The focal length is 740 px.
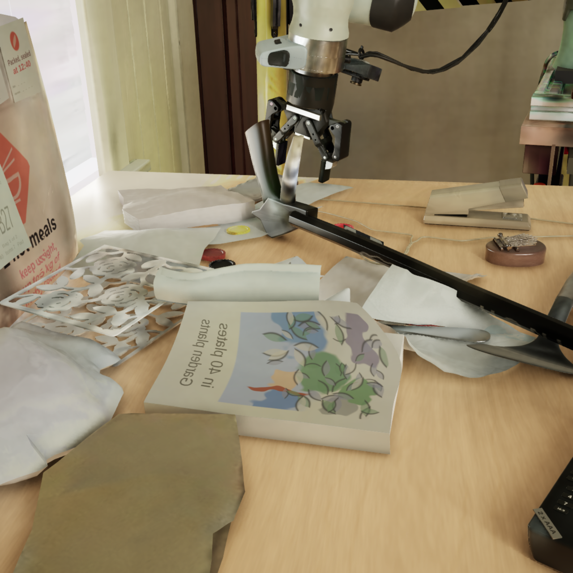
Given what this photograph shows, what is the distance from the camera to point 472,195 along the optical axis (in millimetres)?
973

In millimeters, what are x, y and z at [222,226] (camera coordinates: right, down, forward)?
(-88, -82, 1016)

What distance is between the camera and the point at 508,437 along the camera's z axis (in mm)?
575

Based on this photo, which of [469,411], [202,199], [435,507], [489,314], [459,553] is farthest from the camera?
[202,199]

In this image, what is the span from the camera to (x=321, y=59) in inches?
41.03

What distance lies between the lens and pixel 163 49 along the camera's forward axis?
63.97 inches

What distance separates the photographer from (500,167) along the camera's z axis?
2687 mm

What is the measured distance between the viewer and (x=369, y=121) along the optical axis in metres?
2.705

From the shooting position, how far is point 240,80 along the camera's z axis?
231.8cm

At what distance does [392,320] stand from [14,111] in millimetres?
458

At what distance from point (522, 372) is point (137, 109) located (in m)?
1.085

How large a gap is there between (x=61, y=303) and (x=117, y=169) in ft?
2.352

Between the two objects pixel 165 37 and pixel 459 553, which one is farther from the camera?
pixel 165 37

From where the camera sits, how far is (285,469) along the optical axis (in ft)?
1.795

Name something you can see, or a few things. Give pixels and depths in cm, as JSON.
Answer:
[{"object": "white napkin holder", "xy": [120, 297], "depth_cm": 73.7}, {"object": "paperback", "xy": [294, 372], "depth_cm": 60.7}]

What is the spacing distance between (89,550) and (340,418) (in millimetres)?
206

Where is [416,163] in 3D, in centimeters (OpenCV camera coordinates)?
(48.1, -45.6, 274.0)

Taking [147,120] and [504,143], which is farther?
[504,143]
